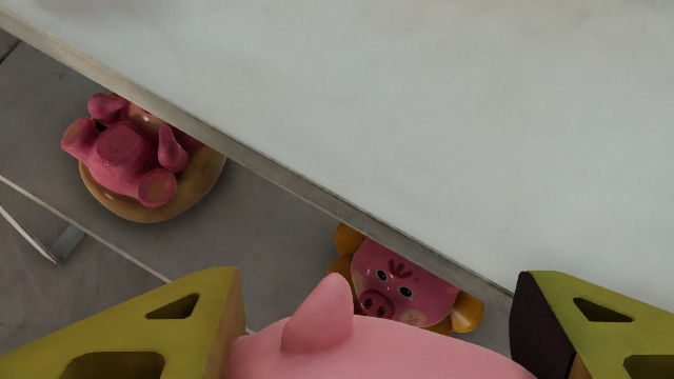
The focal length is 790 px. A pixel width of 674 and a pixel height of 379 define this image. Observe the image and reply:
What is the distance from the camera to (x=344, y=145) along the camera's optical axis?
137mm

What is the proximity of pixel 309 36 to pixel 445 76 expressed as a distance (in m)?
0.026

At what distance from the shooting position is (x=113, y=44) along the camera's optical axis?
14.3 centimetres

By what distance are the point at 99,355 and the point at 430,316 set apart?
0.183 meters

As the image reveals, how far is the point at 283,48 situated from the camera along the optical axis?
0.473 ft

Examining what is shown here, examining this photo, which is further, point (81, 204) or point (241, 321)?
point (81, 204)

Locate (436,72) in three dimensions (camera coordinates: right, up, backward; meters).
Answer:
(0.018, 0.021, -0.143)

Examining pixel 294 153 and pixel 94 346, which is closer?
pixel 94 346

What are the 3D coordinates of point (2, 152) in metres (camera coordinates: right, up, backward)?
(-0.137, 0.015, -0.322)

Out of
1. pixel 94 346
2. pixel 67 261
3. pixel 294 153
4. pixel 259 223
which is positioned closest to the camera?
pixel 94 346

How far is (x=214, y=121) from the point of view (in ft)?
0.453

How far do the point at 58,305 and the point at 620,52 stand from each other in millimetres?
392

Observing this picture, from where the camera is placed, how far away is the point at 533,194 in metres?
0.135

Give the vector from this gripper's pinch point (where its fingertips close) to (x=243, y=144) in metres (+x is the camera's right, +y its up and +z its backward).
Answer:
(-0.023, 0.022, -0.027)

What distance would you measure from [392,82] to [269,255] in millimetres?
177

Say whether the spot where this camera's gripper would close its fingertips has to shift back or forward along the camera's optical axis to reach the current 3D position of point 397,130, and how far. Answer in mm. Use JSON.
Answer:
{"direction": "forward", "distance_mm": 29}

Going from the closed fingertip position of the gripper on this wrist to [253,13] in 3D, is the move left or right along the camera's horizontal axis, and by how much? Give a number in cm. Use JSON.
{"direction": "left", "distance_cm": 2.2}

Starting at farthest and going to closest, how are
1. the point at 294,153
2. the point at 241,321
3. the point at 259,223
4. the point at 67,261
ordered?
the point at 67,261, the point at 259,223, the point at 294,153, the point at 241,321

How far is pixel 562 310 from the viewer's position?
93 mm

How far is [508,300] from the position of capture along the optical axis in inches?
5.13

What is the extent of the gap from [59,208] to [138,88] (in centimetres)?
18.9

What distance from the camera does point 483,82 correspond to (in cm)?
14.3

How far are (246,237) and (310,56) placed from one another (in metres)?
0.176

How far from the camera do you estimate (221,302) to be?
9.4cm

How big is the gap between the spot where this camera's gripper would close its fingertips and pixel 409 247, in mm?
26

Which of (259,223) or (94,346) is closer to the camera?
(94,346)

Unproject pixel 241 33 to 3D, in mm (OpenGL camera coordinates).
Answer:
(-18, 29, -145)
